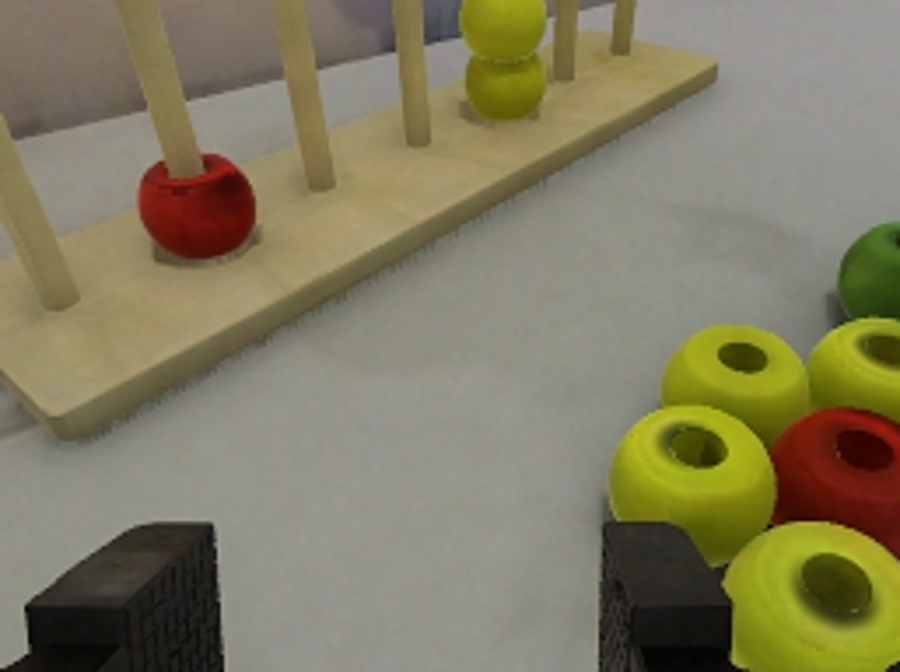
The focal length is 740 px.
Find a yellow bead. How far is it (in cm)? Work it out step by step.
Pixel: (506, 19)
Endpoints: (458, 21), (546, 21)
Size in the image = 546 - 458 = 88 px
Actual size ≈ 2.8 cm
Depth = focal length · actual size / size in the image = 740 · 2.8 / 88 = 23.5 cm
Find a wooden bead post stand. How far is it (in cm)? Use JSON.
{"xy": [43, 330], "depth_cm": 16.7}
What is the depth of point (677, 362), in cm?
14.3
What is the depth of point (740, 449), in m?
0.123
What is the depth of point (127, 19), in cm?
15.9
